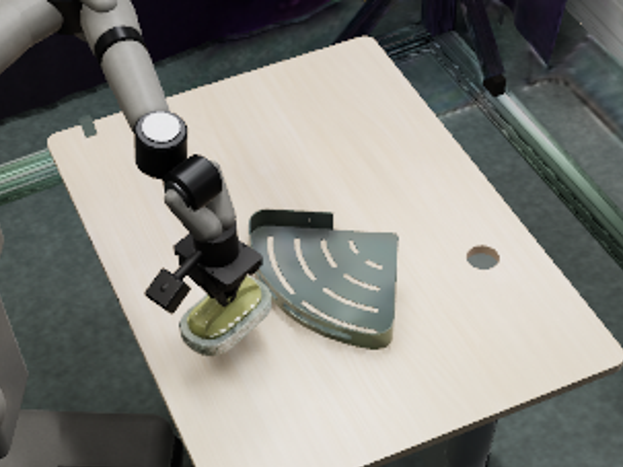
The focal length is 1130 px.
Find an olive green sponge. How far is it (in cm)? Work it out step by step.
Position in the image: (204, 326)
Endpoints: (187, 346), (265, 284)
Size in pixels = sqrt((265 - 187)**2 + (346 - 284)**2) = 100 px
Actual size ~ 13.9 cm
Distance from the camera = focal length * actual size / size in pixels = 1130 * 13.9 / 100 = 157.1 cm
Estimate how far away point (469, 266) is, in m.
1.653
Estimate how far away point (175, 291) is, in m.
1.379
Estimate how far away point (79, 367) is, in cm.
238.8
